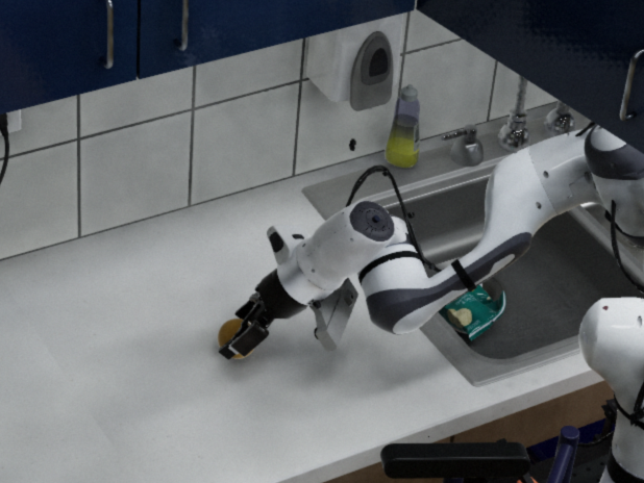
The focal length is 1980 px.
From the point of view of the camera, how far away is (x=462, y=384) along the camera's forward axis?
10.030ft

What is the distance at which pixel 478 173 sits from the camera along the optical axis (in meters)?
3.492

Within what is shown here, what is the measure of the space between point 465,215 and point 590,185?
26.90 inches

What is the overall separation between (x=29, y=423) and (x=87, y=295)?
0.301 metres

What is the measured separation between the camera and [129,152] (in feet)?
10.523

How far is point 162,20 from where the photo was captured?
8.501 feet

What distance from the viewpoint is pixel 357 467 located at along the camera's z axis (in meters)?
2.947

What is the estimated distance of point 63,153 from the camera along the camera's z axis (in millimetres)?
3137

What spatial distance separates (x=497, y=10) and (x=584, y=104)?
0.180m

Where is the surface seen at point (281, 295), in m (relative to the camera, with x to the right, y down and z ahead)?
(-0.059, 0.079, 2.930)

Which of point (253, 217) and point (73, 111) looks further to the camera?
point (253, 217)

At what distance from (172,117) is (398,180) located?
45.2 centimetres

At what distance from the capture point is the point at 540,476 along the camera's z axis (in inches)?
115.04

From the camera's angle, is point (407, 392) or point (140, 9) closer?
point (140, 9)

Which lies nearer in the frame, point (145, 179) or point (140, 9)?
point (140, 9)

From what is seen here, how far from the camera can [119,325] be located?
310.6 centimetres

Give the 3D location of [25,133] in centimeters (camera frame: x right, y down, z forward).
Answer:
(-45.9, -16.7, 307.5)
